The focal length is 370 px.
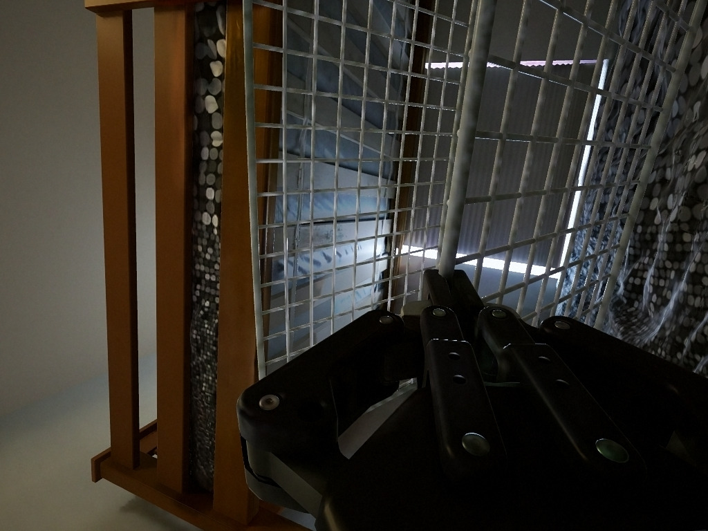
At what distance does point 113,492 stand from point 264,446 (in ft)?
4.083

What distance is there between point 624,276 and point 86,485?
1.402m

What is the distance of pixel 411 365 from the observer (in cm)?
12.2

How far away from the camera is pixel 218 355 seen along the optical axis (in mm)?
733

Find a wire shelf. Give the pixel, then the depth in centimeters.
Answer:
(458,195), 14.6 centimeters

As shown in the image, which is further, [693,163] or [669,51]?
[693,163]

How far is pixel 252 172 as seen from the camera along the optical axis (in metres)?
0.291

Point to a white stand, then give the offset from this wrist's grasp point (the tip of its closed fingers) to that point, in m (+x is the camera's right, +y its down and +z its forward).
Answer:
(247, 41), offset (-0.114, -0.167, 0.090)

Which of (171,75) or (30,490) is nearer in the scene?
(171,75)

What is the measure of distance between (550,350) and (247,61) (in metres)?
0.268

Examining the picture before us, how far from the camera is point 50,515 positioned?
915 mm

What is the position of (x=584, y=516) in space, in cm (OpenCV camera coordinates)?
(4.0, 4.4, 6.5)

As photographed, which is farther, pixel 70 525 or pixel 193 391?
pixel 70 525

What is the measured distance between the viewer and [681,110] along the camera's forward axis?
0.614m

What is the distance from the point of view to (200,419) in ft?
2.650

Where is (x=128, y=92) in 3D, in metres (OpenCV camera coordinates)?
(-0.442, -0.340, 0.730)

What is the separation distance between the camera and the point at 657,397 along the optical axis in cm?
9.7

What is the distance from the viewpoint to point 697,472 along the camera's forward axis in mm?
73
